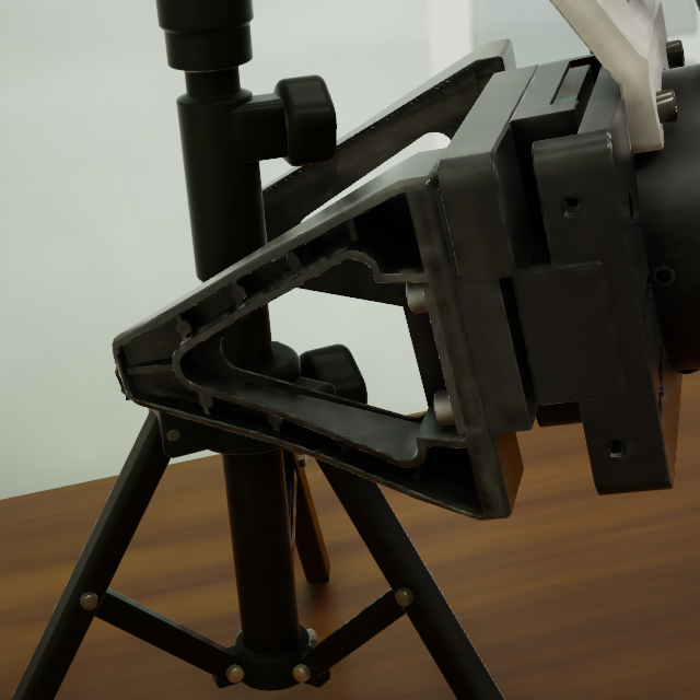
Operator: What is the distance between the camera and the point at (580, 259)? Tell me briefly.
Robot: Its depth is about 24.2 centimetres.
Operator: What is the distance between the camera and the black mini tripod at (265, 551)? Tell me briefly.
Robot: Its depth is about 33.8 centimetres.
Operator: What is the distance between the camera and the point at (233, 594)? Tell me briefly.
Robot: Its depth is about 43.2 centimetres.
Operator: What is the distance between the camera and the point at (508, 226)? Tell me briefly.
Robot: Its depth is about 24.1 centimetres.
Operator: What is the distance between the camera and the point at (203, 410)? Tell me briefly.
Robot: Its depth is about 28.6 centimetres.
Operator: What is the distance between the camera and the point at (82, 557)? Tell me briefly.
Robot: Its depth is about 32.7 centimetres.
